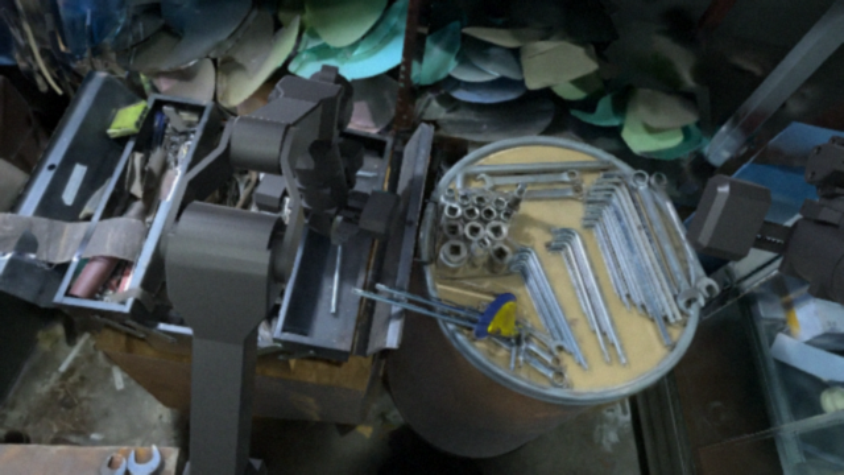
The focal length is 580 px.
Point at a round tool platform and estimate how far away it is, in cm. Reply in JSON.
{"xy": [602, 374], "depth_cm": 74.0}
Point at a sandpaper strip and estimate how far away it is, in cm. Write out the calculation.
Pixel: (53, 239)
Endpoints: (40, 259), (44, 217)
Span in the image = sqrt((44 - 40)**2 + (259 - 217)**2) = 42 px
Actual span ~ 5.5 cm
Depth = focal length * actual span / span in the image = 580 * 5.5 / 42 = 76.0 cm
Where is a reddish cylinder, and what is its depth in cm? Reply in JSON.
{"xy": [82, 290], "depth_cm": 73.7}
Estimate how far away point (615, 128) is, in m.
1.23
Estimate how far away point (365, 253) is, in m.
0.80
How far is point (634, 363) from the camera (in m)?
0.75
